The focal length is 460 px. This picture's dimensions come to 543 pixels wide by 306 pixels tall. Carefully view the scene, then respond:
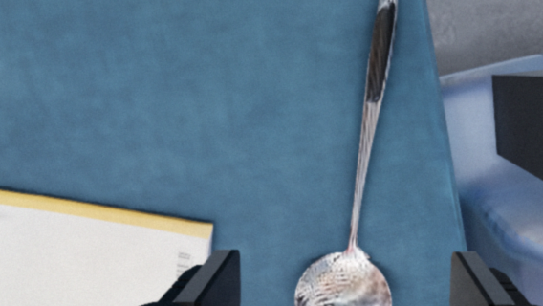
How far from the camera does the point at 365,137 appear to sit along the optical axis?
1.132 feet

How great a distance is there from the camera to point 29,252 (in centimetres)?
41.3

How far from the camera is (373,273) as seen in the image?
0.36m

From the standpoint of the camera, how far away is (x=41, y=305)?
16.51 inches

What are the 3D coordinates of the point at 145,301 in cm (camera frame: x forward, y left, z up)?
(40.4, 9.8, -12.1)

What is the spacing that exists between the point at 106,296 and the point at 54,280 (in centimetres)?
4.4

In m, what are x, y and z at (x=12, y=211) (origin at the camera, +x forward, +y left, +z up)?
(0.408, 0.199, -0.045)

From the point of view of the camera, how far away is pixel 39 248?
1.347 ft

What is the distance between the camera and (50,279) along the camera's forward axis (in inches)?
16.32

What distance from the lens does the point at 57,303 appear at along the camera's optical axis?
417 millimetres

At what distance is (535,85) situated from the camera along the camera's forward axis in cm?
54.4

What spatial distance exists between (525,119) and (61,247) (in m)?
0.57

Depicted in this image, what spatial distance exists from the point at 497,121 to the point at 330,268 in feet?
1.66

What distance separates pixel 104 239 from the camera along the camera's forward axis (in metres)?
0.40

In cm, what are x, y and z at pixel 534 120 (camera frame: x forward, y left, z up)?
(56.1, -35.6, 4.3)
